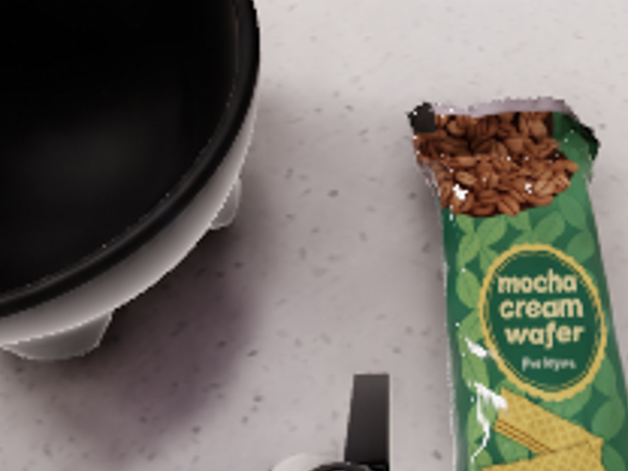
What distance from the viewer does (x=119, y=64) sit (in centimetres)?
23.5

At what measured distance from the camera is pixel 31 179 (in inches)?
9.16

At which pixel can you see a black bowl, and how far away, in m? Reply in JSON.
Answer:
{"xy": [80, 122], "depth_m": 0.237}

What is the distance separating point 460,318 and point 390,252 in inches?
1.59

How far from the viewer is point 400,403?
200 millimetres

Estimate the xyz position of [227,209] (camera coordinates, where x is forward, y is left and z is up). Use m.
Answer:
(0.220, 0.022, 0.007)

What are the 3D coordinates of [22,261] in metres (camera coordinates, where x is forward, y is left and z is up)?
(0.217, 0.074, -0.006)

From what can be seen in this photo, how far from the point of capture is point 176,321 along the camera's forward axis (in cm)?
21.7

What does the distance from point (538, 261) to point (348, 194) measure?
2.45 inches

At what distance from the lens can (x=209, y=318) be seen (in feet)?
0.709

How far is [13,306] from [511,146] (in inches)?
4.89

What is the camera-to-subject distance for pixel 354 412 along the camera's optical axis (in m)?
0.142

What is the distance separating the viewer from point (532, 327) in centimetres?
17.9

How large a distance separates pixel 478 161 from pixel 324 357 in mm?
63

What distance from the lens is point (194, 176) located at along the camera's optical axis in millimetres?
162
